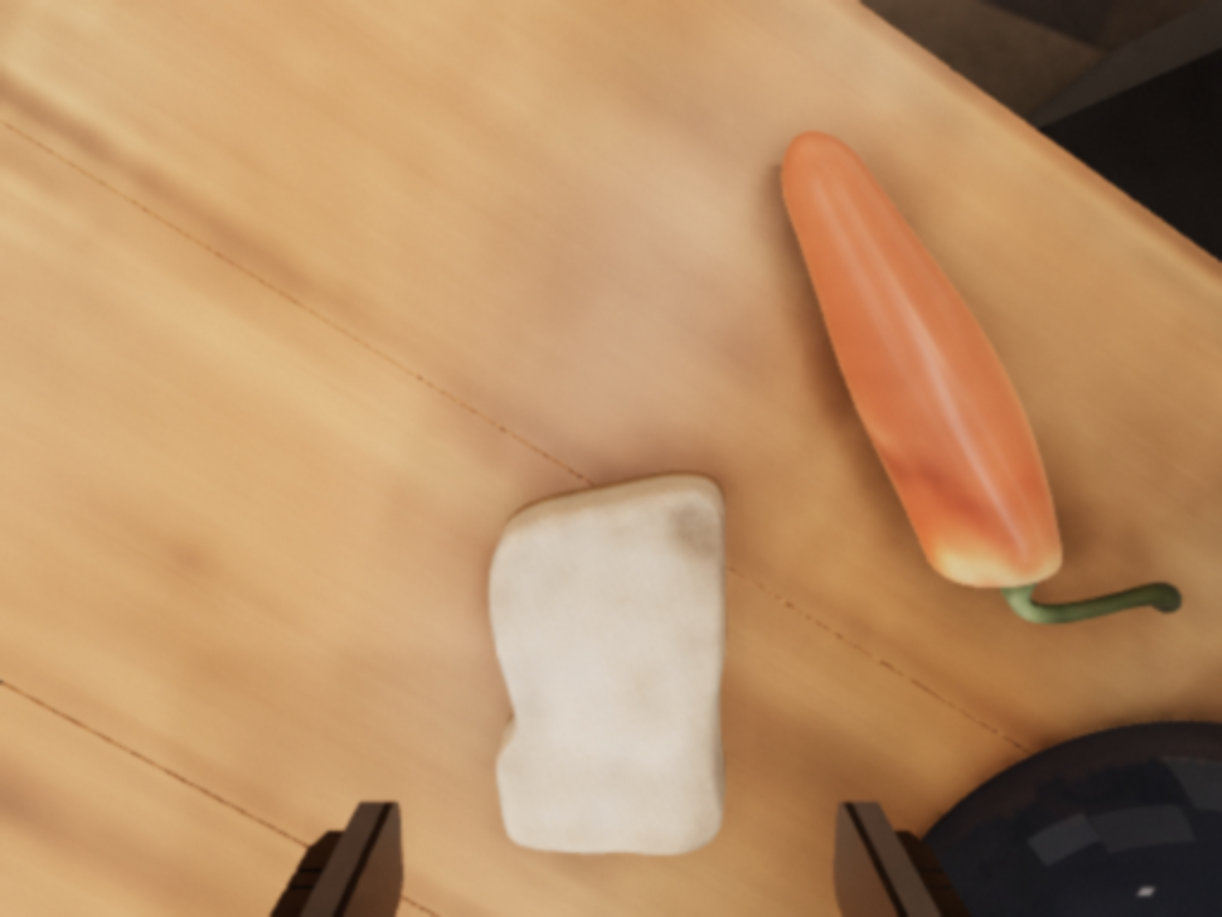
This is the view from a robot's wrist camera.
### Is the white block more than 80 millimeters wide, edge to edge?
no

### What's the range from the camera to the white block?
225 millimeters

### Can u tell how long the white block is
108 millimeters

